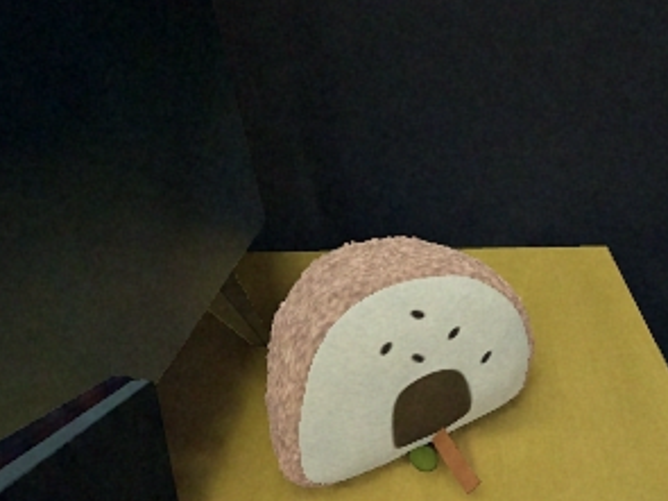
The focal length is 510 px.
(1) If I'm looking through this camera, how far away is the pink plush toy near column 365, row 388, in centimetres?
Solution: 33.3 cm
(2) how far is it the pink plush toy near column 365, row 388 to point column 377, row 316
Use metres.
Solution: 0.050 m
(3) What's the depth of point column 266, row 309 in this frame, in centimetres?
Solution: 57.5 cm
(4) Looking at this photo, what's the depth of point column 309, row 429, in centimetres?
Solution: 33.3 cm
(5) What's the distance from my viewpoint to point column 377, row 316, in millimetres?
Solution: 336 mm
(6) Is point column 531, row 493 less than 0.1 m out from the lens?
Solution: no
